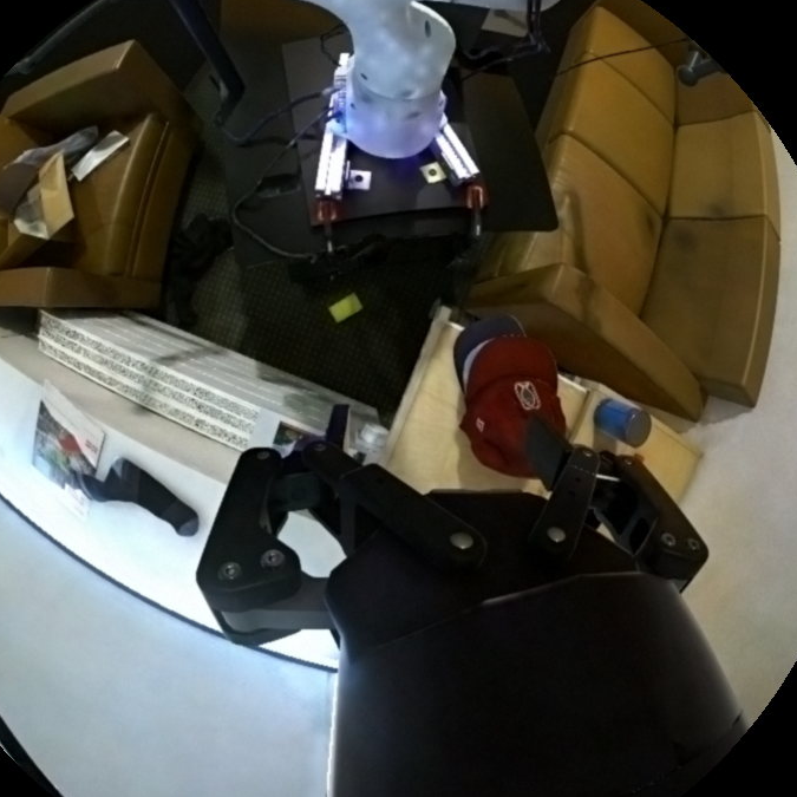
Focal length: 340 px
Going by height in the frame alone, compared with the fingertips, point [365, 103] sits higher.
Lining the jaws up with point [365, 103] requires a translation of 1.9 inches to the left and 11.7 inches up.
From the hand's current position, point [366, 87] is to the left.
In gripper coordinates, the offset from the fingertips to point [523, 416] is 8.2 inches to the right, 6.1 inches down and 12.6 inches forward.
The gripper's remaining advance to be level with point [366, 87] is 10.5 inches.
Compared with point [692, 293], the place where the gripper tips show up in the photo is lower.
